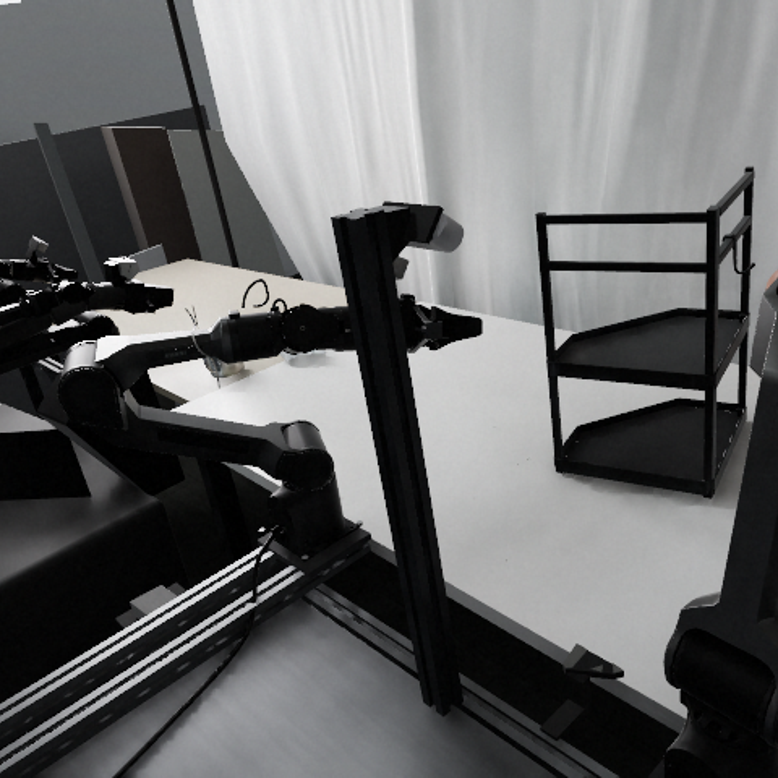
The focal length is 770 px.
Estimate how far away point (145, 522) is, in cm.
173.4
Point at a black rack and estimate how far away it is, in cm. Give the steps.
Pixel: (681, 354)
Opposite edges: (544, 332), (748, 332)
Span in pixels = 748 - 544 = 204 px
Real span ≈ 29.1 cm
Distance = focal length · real span / span in pixels = 770 · 29.1 / 204 = 109.8 cm
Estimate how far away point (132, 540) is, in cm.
172.2
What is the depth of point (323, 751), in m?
0.77
